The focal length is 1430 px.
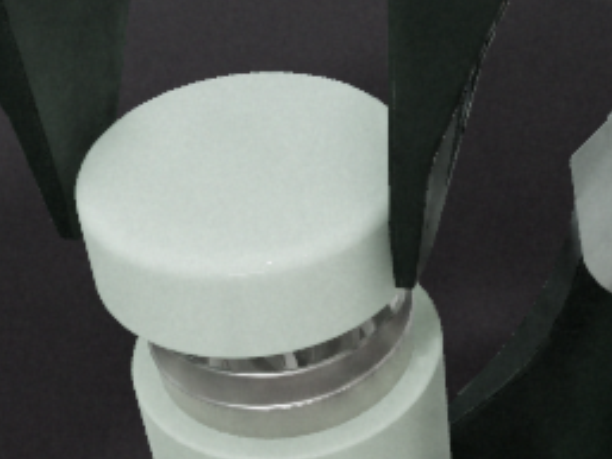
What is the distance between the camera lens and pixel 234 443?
262 millimetres

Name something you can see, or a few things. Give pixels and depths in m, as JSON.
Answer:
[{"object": "white round cup lid", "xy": [198, 172], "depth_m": 0.251}]

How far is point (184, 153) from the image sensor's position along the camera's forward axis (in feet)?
0.842

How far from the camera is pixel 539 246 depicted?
51.8 centimetres

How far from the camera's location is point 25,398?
0.489 metres

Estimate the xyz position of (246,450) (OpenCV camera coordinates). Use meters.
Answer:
(-0.011, 0.040, 0.260)

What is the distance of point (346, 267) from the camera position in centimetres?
23.7

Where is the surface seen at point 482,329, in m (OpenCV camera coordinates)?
(0.061, 0.034, 0.488)

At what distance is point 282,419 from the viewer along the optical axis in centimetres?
25.8

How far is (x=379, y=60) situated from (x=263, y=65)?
0.051 metres

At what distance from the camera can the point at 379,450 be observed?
10.37 inches

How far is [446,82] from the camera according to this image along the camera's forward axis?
0.701 ft
